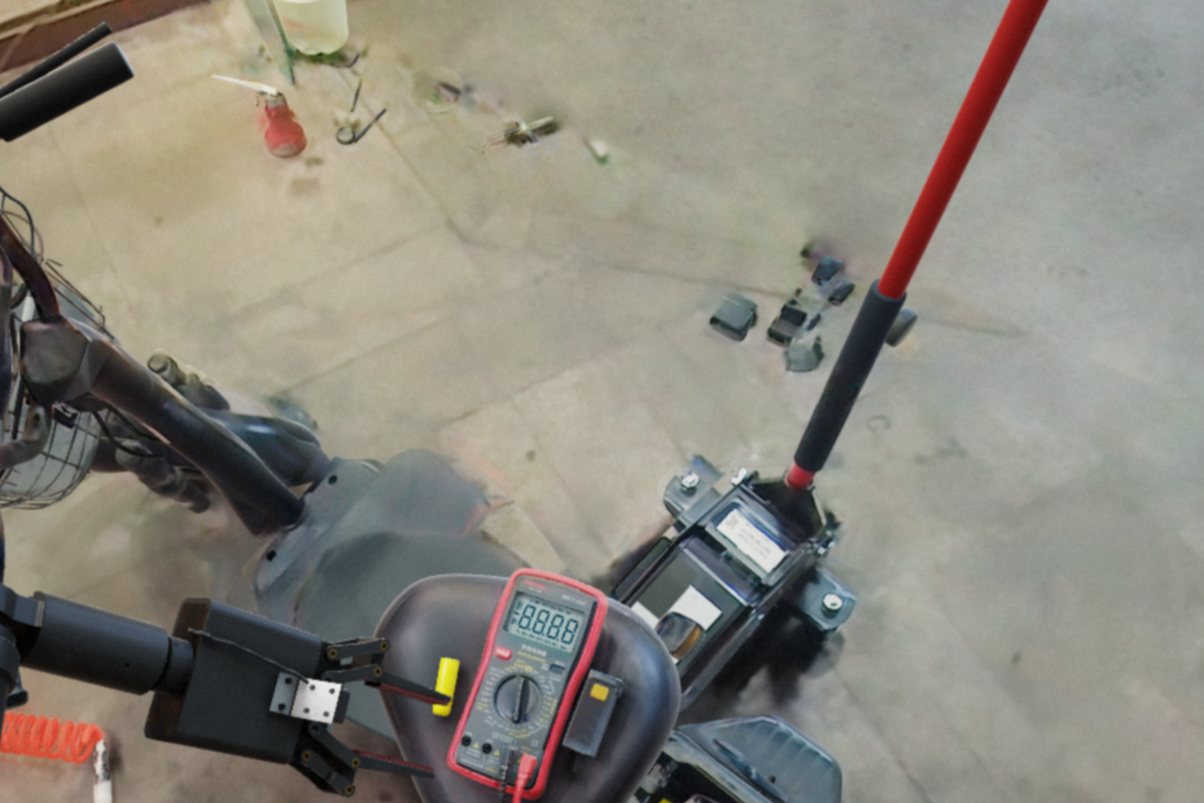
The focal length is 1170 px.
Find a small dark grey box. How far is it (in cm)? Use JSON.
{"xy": [592, 716], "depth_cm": 98.6}
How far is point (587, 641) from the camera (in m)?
1.010
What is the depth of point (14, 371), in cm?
107.5
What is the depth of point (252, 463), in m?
1.497
